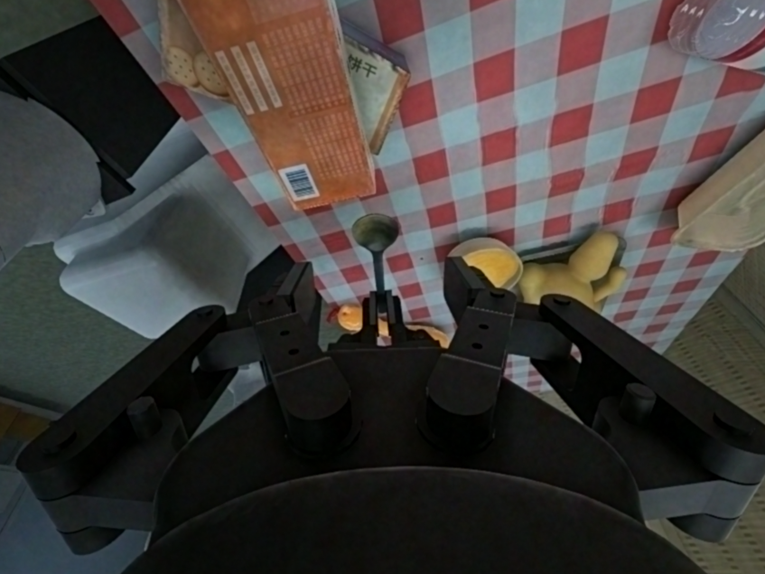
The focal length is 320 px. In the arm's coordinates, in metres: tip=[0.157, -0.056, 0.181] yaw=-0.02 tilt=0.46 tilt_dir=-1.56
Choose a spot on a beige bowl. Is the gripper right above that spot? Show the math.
Beige bowl: at (466, 251)
Spot straight below the gripper: (367, 99)
Error right in the picture ≈ 0.130 m
Error up in the picture ≈ -0.207 m
Picture right, in the arm's axes = (cos(yaw), sin(yaw)) = (cos(-0.02), sin(-0.02)) = (1.000, -0.020)
Picture up, in the arm's axes = (-sin(yaw), cos(yaw)) = (0.020, 1.000)
Move = error right × picture right + error up × picture up = 0.130 × (1.000, -0.020) + (-0.207) × (0.020, 1.000) = (0.126, -0.210) m
New position = tip + move = (0.157, -0.056) + (0.126, -0.210) = (0.283, -0.266) m
Length of the move = √(0.126² + (-0.210)²) = 0.245 m
Lined up (within 0.02 m)? 0.245 ≥ 0.02, so no
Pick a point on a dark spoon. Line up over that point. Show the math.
Dark spoon: at (377, 240)
Spot straight below the gripper: (367, 99)
Error right in the picture ≈ 0.002 m
Error up in the picture ≈ -0.049 m
Picture right, in the arm's axes = (cos(yaw), sin(yaw)) = (cos(-0.02), sin(-0.02)) = (1.000, -0.020)
Picture up, in the arm's axes = (-sin(yaw), cos(yaw)) = (0.020, 1.000)
Move = error right × picture right + error up × picture up = 0.002 × (1.000, -0.020) + (-0.049) × (0.020, 1.000) = (0.001, -0.049) m
New position = tip + move = (0.157, -0.056) + (0.001, -0.049) = (0.158, -0.105) m
Length of the move = √(0.001² + (-0.049)²) = 0.049 m
Lined up before the move (within 0.02 m)? 0.049 ≥ 0.02, so no
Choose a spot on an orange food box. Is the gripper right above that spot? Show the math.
Orange food box: at (274, 29)
Spot straight below the gripper: (367, 99)
Error right in the picture ≈ -0.061 m
Error up in the picture ≈ 0.066 m
Picture right, in the arm's axes = (cos(yaw), sin(yaw)) = (cos(-0.02), sin(-0.02)) = (1.000, -0.020)
Picture up, in the arm's axes = (-sin(yaw), cos(yaw)) = (0.020, 1.000)
Move = error right × picture right + error up × picture up = -0.061 × (1.000, -0.020) + 0.066 × (0.020, 1.000) = (-0.060, 0.067) m
New position = tip + move = (0.157, -0.056) + (-0.060, 0.067) = (0.097, 0.011) m
Length of the move = √((-0.060)² + 0.067²) = 0.090 m
Lined up (within 0.02 m)? 0.090 ≥ 0.02, so no
